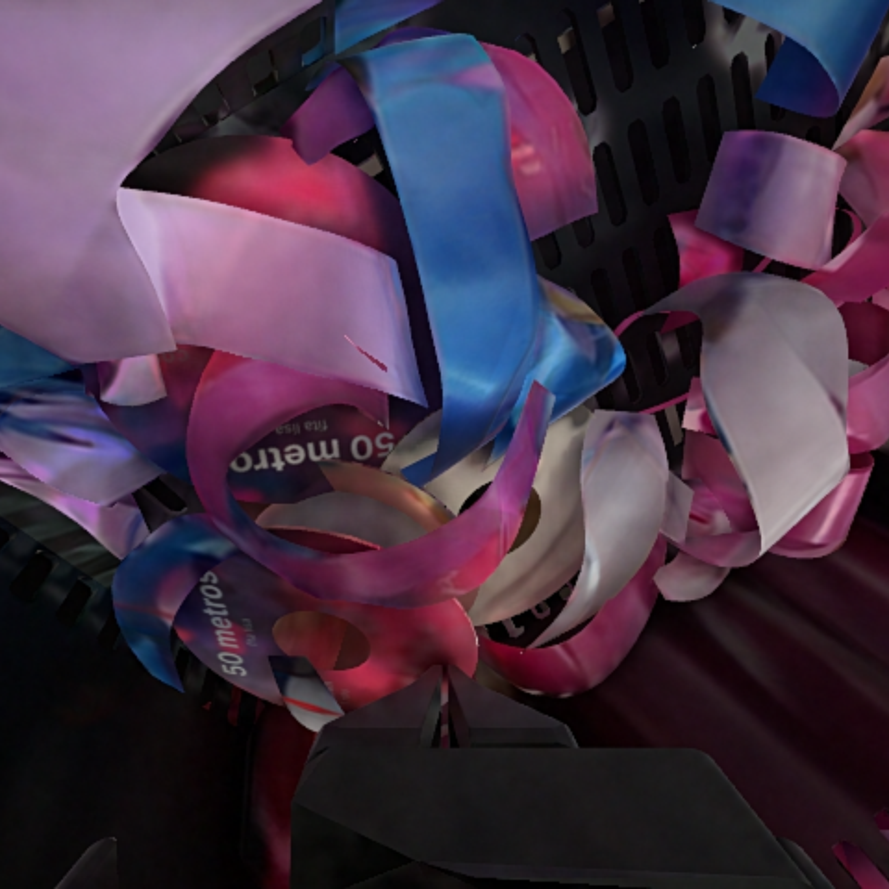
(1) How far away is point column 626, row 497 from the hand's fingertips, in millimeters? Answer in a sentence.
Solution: From the fingertips, the distance to point column 626, row 497 comes to 96 mm.
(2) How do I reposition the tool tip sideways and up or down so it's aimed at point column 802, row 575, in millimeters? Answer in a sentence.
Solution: Getting the TCP in line with point column 802, row 575 takes 149 mm right and 26 mm up.
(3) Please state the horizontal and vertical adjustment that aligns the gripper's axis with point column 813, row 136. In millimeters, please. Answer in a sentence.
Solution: Lining the jaws up with point column 813, row 136 requires a translation of 158 mm right and 212 mm up.
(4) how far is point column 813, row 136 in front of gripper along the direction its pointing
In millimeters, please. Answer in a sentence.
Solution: Along the tool axis, point column 813, row 136 sits beyond the tool tip by 49 mm.
